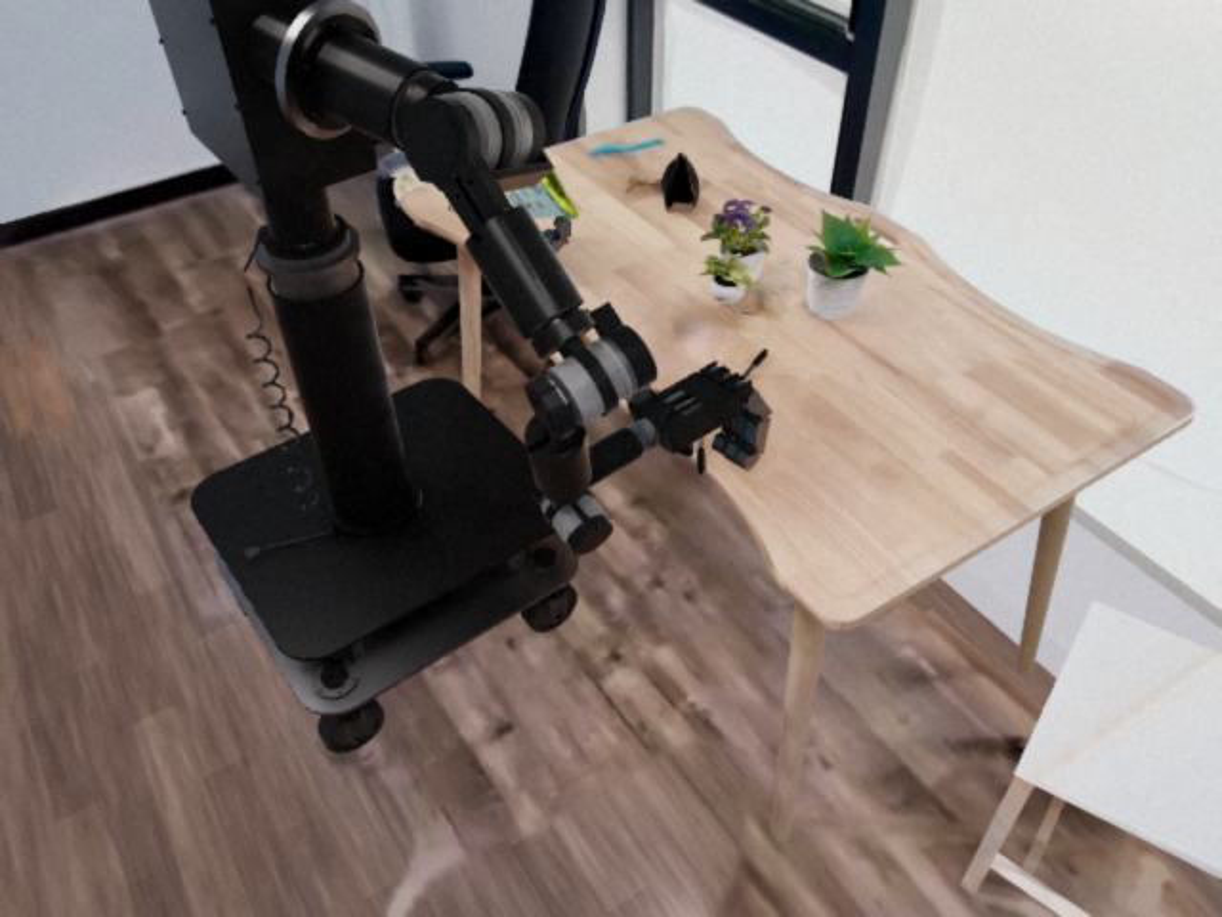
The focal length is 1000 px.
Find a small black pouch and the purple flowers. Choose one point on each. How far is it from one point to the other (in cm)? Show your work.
Small black pouch: pixel (684, 176), depth ≈ 206.1 cm
Purple flowers: pixel (745, 234), depth ≈ 181.2 cm
Offset across the image ≈ 19.8 cm
Depth offset = 206.1 − 181.2 = 24.9 cm
Straight-line distance = √(offset across the image² + depth offset²) = √(19.8² + 24.9²) = 31.8 cm
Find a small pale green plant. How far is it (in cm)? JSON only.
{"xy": [730, 281], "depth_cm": 184.2}
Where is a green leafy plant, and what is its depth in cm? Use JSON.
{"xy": [850, 245], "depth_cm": 177.6}
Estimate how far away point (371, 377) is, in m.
1.720
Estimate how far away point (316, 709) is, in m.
1.851
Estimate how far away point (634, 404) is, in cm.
146.5
